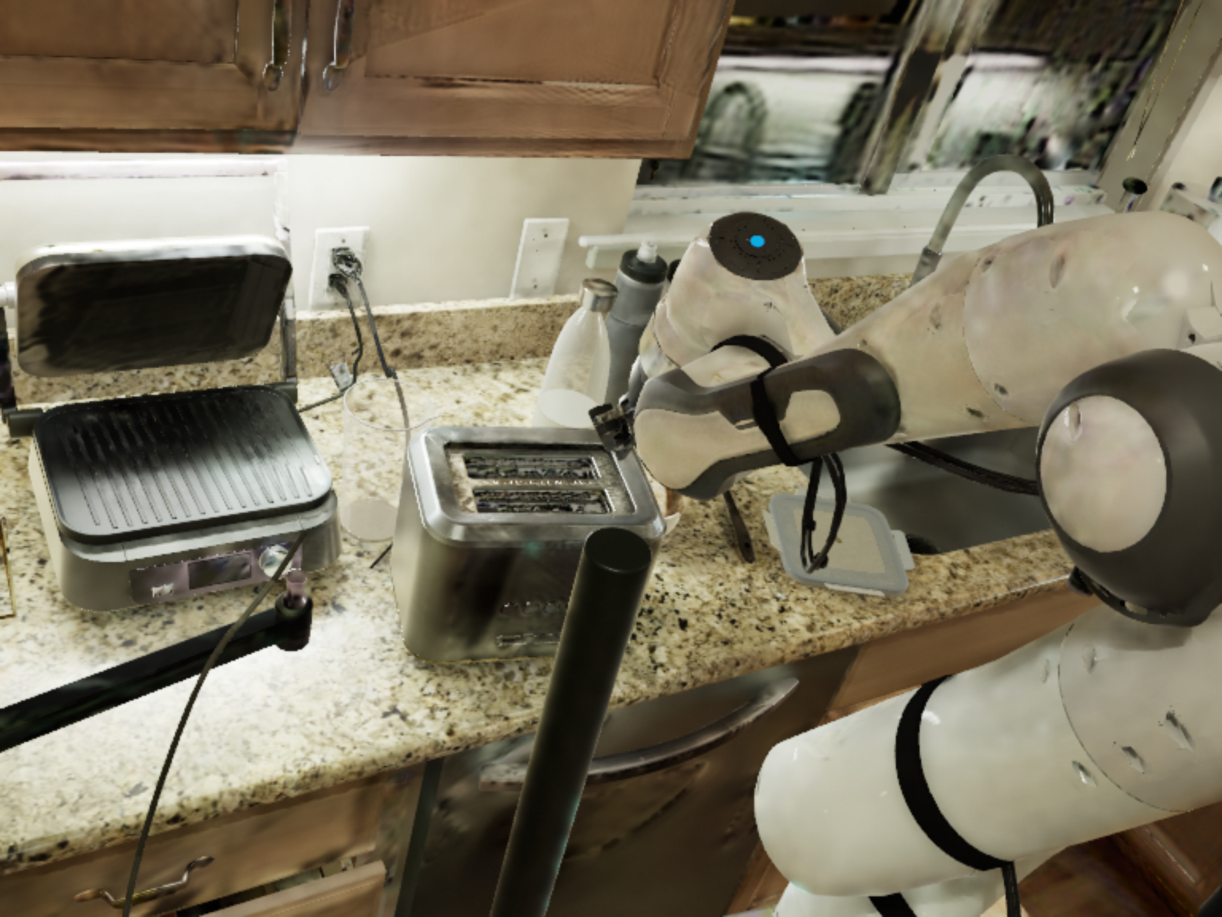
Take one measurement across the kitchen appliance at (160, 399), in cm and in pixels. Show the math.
Real size ≈ 49.2 cm
Edge pixels: (125, 159), (189, 596)
Size in pixels = √((189 − 125)² + (596 − 159)²) = 442 px
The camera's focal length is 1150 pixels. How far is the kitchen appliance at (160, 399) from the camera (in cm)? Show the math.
Depth = focal length × real size / size in pixels = 1150 × 49.2 / 442 = 128.0 cm
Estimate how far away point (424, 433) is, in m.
1.223
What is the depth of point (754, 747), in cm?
157.5
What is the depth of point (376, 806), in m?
1.227
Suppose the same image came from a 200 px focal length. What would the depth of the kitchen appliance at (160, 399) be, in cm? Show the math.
Depth = focal length × real size / size in pixels = 200 × 49.2 / 442 = 22.3 cm
